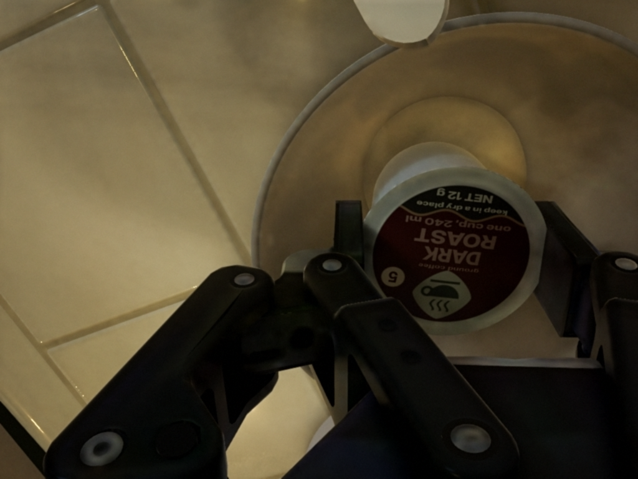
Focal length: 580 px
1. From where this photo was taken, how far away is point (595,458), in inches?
3.1 inches
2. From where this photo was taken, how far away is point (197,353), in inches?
3.8 inches
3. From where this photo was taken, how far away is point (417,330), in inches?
3.7 inches
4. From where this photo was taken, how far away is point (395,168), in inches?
6.7 inches
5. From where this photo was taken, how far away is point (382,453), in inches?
3.1 inches
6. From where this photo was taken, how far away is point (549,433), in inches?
3.2 inches
